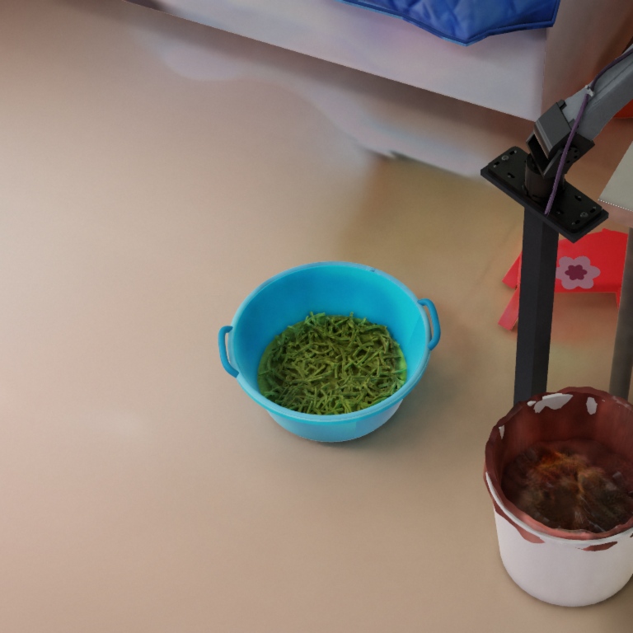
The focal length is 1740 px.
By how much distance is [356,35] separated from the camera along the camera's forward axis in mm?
3448

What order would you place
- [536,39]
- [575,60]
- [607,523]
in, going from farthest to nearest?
[575,60] → [536,39] → [607,523]

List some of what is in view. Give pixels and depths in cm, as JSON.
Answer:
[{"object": "blue basin", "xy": [316, 288], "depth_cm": 344.7}]

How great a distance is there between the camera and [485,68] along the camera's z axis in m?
3.35

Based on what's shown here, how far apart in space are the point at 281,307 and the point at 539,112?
0.63 meters

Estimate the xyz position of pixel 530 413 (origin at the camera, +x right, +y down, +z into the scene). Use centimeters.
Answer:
(37.7, 17.0, 306.2)

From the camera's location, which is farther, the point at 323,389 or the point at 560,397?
the point at 323,389

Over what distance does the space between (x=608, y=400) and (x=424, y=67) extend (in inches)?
31.50

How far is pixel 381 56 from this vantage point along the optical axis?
3.46 m

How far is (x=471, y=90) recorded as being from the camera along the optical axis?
341.0 centimetres

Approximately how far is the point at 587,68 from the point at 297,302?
769 mm

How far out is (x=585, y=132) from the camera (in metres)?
2.69

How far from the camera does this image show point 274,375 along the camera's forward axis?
3386mm

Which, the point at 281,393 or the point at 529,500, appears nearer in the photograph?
the point at 529,500

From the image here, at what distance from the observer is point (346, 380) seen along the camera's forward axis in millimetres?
3357

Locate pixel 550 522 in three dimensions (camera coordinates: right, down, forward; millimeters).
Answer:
(405, 357, 3012)

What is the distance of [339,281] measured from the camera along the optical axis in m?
3.44

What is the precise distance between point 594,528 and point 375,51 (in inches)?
41.92
